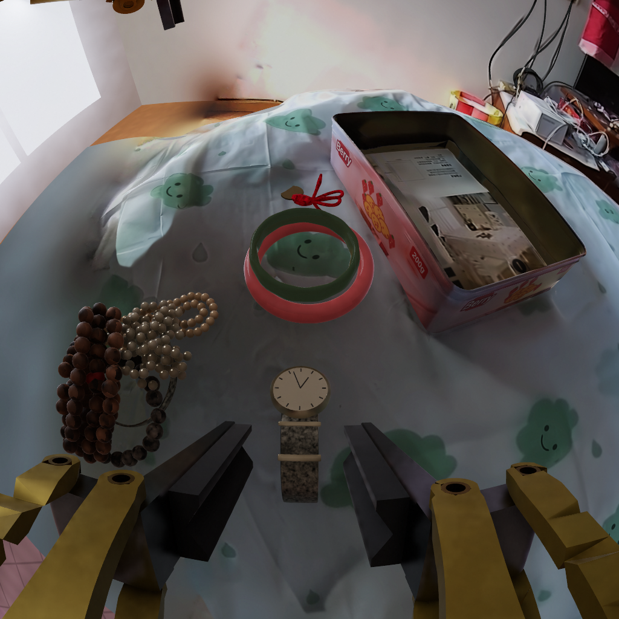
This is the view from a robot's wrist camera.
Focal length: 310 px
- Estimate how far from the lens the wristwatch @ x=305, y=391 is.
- 0.13 m
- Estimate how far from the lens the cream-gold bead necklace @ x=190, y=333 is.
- 0.18 m
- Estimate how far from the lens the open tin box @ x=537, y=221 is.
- 0.21 m
